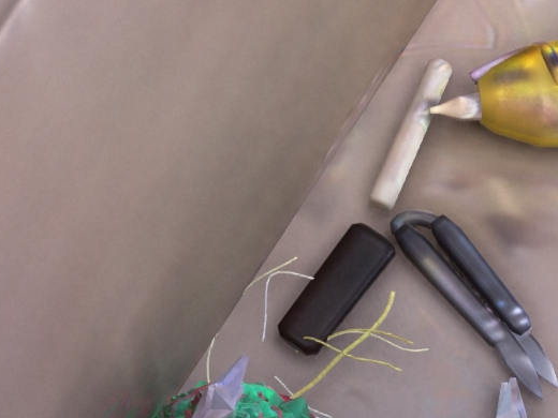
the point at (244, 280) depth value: 113 cm.
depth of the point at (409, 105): 116 cm.
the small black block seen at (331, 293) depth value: 113 cm.
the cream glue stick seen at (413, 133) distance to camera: 116 cm.
